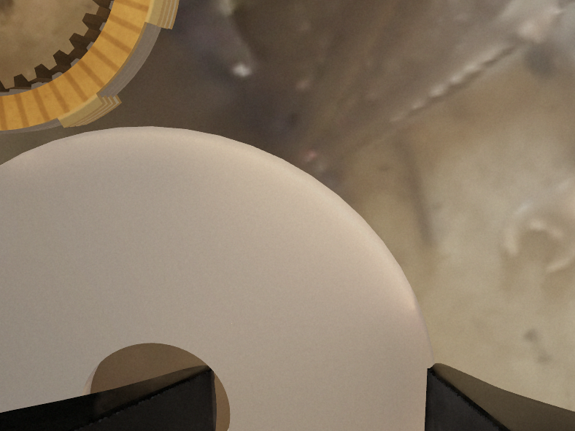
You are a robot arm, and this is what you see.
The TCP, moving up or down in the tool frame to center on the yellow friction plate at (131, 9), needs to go 9.2 cm up.
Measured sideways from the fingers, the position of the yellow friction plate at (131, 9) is 6.4 cm to the left.
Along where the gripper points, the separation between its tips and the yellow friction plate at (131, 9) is 7.8 cm.
